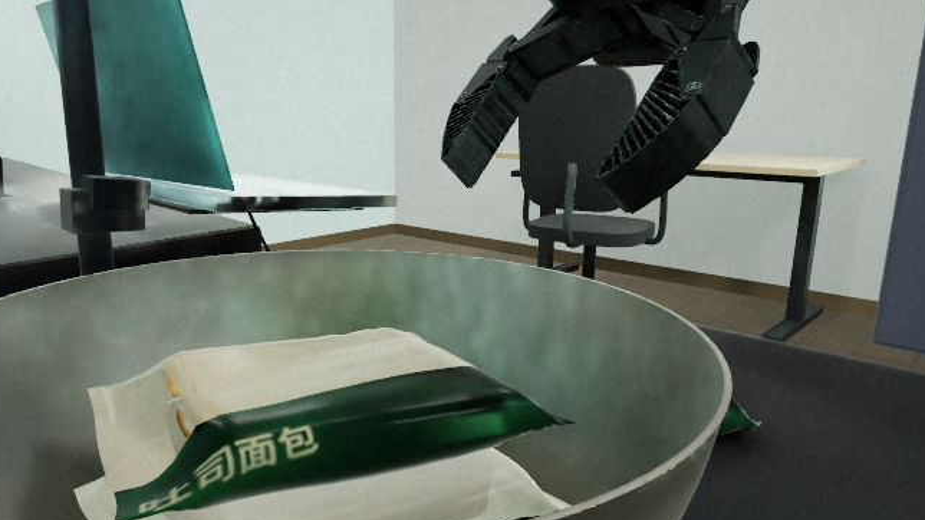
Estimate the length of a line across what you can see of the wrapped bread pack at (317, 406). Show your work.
Real size ≈ 13.9 cm
Endpoints: (99, 448), (488, 374)
Size in the image = √((488 - 99)² + (448 - 374)²) = 396 px
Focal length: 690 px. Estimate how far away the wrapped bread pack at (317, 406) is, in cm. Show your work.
Distance from the camera = focal length × real size / size in the image = 690 × 13.9 / 396 = 24.2 cm
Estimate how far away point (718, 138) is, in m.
0.281
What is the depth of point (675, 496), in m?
0.163
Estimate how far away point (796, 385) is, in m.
0.543
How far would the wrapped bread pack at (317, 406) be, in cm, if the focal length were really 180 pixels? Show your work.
Distance from the camera = focal length × real size / size in the image = 180 × 13.9 / 396 = 6.3 cm
